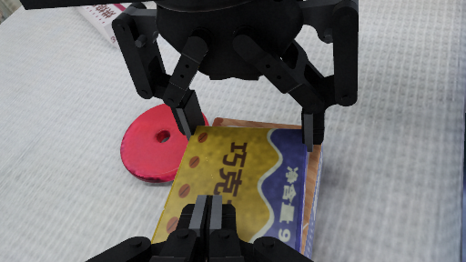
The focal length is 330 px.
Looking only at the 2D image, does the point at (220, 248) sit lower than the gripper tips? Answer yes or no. Yes.
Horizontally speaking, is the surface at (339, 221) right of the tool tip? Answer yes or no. Yes.
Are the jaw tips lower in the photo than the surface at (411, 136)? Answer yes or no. Yes.
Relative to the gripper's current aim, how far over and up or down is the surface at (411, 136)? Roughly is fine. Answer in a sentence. The horizontal and vertical correction to target the surface at (411, 136) is 17 centimetres right and 1 centimetre up.
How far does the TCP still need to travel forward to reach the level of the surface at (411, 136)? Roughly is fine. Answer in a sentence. The forward offset of the surface at (411, 136) from the gripper's fingertips along the approach axis is 11 centimetres.
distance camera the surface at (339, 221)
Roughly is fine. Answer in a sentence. The surface at (339, 221) appears at a camera distance of 25 centimetres.
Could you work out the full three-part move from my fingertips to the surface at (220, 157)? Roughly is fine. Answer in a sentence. For the tool tip to get to the surface at (220, 157), move it 0 centimetres right, 1 centimetre up and 6 centimetres forward.
